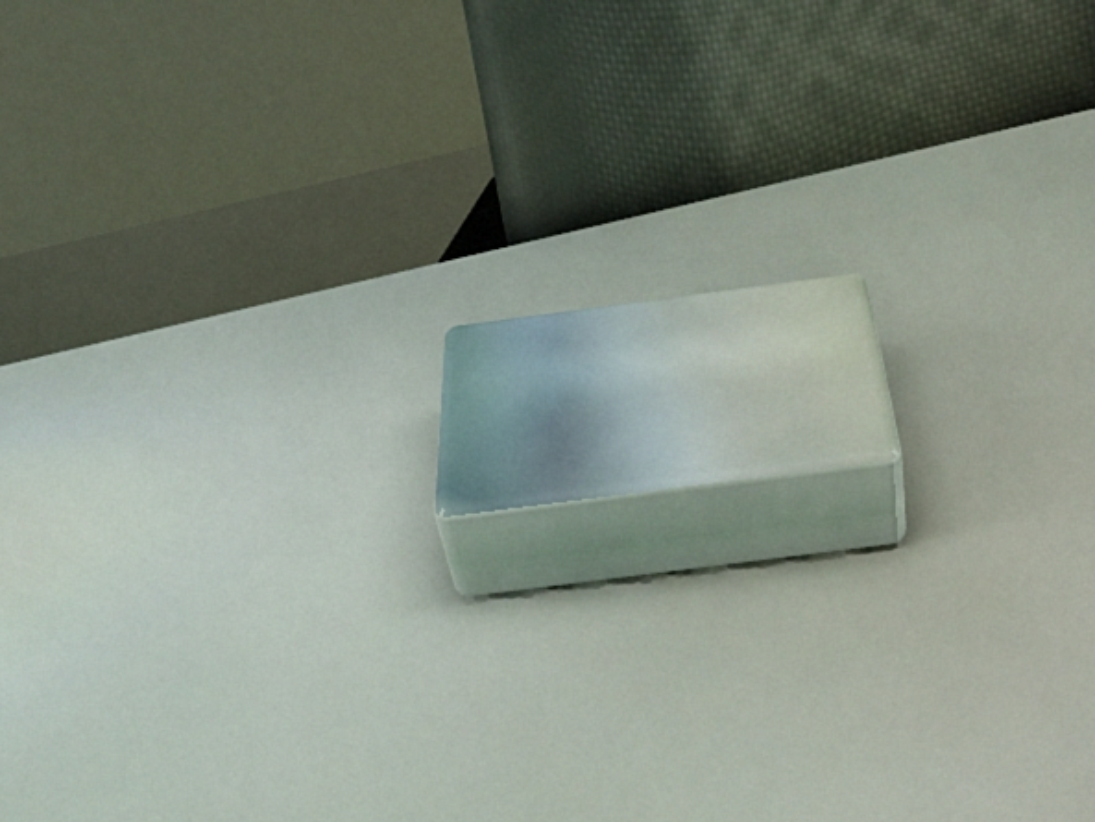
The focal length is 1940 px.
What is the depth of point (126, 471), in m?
0.59
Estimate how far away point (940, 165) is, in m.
0.65
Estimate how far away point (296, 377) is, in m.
0.61
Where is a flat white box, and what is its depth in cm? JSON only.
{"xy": [628, 483], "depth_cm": 50.7}
